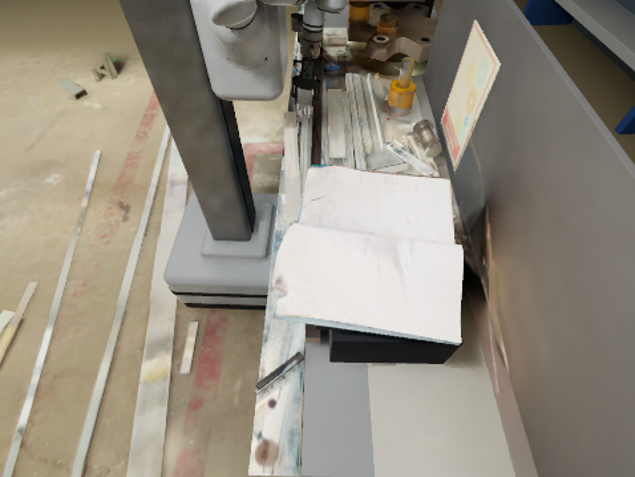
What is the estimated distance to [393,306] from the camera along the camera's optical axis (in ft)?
2.032

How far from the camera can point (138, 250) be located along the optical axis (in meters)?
1.819

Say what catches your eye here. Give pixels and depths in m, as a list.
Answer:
- long thin strip (87, 437): 1.313 m
- yellow cylinder (401, 108): 1.170 m
- open paper notebook (371, 227): 0.725 m

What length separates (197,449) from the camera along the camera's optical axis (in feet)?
4.259

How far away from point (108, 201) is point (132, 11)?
1.517 metres

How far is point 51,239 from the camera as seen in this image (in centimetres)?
186.5

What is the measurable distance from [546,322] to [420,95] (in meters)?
0.947

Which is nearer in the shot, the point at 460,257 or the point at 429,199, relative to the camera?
the point at 460,257

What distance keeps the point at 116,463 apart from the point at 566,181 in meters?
1.609

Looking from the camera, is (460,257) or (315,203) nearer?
(460,257)

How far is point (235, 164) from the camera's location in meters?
1.162

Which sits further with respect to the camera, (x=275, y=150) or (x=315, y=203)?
(x=275, y=150)

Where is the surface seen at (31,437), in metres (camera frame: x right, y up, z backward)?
(-1.081, -0.753, -1.318)

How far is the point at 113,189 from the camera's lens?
208.5 cm

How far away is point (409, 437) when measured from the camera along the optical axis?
0.631 meters

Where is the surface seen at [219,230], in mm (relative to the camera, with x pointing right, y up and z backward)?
(-384, 30, -1388)

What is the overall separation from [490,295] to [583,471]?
0.346m

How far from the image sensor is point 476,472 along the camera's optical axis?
601 mm
